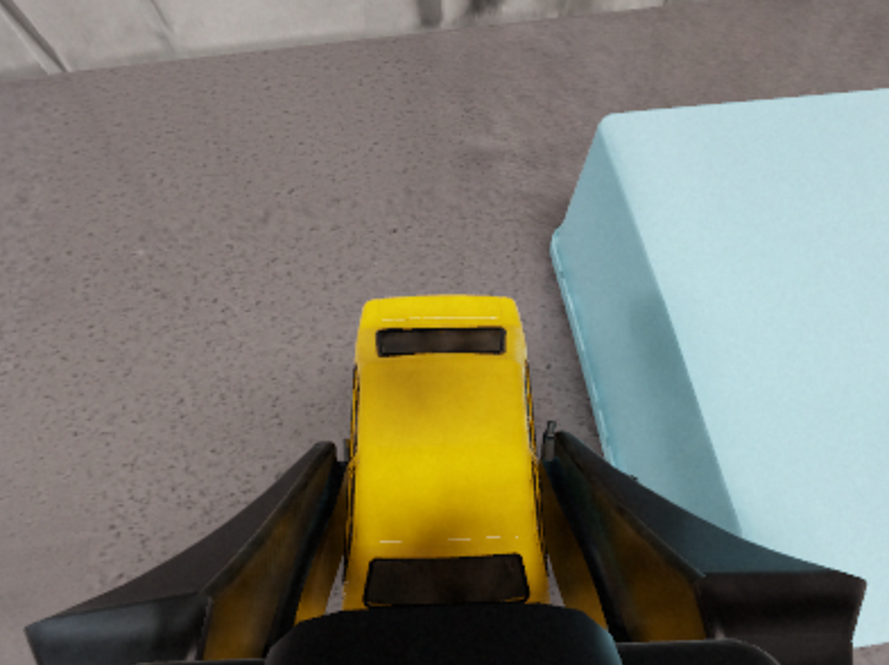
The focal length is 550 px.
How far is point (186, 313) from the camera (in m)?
0.325
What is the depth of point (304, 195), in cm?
36.6
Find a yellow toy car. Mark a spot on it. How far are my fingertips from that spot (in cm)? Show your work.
Where the fingertips would meet: pixel (443, 464), depth ≈ 13.5 cm
Yellow toy car: pixel (460, 365), depth ≈ 12.1 cm
Ahead = object depth − fingertip depth = 12.1 − 13.5 = -1.4 cm
Right of the fingertips ≈ 0.4 cm
Down from the fingertips ≈ -2.5 cm
Straight-line distance = √(ahead² + right² + down²) = √((-1.4)² + 0.4² + (-2.5)²) = 2.9 cm
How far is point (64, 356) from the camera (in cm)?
31.2
